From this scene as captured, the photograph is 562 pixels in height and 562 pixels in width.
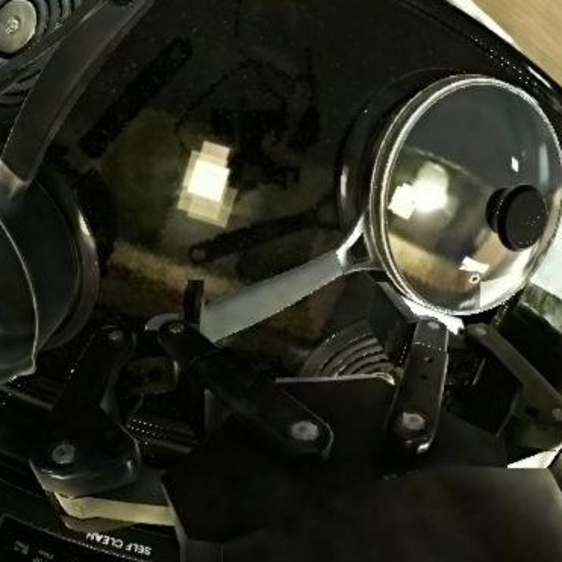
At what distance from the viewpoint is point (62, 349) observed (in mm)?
364

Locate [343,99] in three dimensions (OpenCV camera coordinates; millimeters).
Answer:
(58, -156, 292)

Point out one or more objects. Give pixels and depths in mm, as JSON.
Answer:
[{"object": "cookware", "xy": [485, 215], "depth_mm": 254}, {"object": "stove burner coil", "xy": [20, 23], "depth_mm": 211}]

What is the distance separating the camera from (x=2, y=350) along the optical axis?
30.4cm

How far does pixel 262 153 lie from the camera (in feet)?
0.999

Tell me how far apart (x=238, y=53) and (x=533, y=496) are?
324 mm

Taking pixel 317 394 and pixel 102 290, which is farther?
pixel 102 290

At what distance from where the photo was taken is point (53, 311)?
26.3cm

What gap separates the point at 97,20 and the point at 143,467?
0.727 ft

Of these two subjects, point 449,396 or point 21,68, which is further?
point 449,396

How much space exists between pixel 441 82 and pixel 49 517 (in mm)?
515

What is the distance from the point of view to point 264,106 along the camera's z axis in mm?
288

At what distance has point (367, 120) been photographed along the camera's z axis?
298 mm

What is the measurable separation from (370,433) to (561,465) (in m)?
0.406

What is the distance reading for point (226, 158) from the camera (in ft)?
0.992

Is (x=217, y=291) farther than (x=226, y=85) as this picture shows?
Yes

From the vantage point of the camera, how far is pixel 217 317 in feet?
0.854

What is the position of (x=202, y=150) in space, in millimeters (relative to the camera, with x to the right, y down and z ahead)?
(-66, -112, 297)
